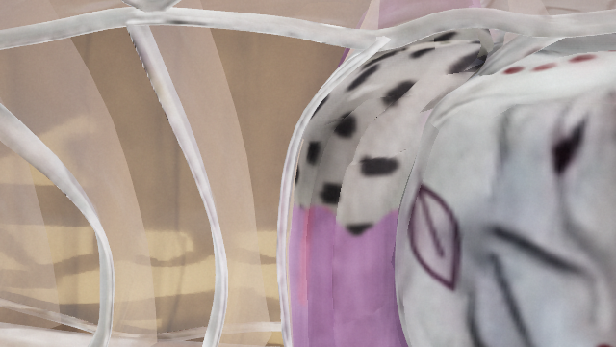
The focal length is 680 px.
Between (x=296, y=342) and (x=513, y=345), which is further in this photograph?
(x=296, y=342)

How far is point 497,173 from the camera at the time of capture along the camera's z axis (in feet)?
0.316

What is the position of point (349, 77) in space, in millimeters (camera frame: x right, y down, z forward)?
(7, -17, 118)

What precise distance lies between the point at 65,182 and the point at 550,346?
8.6 centimetres

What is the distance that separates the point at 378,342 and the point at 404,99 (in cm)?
4.7

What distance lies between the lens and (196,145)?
0.117 m

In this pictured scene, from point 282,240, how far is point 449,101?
3.5 centimetres

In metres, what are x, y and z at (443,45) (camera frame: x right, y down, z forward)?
(0.023, -0.022, 0.115)

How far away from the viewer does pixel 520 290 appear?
0.336 ft

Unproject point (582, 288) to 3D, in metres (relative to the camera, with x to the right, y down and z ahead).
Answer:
(0.041, 0.017, 0.103)

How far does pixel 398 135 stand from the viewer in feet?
0.354

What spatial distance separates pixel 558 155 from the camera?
0.093m

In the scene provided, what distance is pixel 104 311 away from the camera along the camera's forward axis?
134 millimetres

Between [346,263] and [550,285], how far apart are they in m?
0.033

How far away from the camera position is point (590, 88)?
9.4 centimetres

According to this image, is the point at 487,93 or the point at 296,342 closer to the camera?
the point at 487,93

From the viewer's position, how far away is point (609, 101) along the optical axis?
9.2 centimetres

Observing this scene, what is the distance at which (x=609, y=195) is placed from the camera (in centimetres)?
9.6

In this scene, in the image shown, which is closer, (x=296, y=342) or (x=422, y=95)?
(x=422, y=95)

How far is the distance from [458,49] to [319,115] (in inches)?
1.00

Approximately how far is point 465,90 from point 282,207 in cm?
3.4
